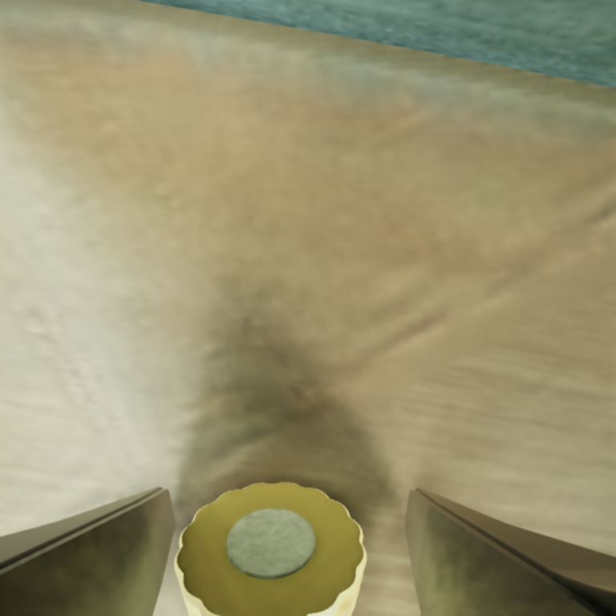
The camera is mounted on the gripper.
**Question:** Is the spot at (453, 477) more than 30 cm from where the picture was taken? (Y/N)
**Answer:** N

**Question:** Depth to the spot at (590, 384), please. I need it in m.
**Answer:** Its depth is about 0.125 m.

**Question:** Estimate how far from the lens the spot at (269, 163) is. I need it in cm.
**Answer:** Somewhere near 12.2 cm.

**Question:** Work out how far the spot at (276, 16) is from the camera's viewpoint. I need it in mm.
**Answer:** 145 mm from the camera.

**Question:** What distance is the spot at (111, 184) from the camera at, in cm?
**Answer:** About 12.1 cm.

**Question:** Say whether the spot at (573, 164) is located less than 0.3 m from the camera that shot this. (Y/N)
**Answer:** Y

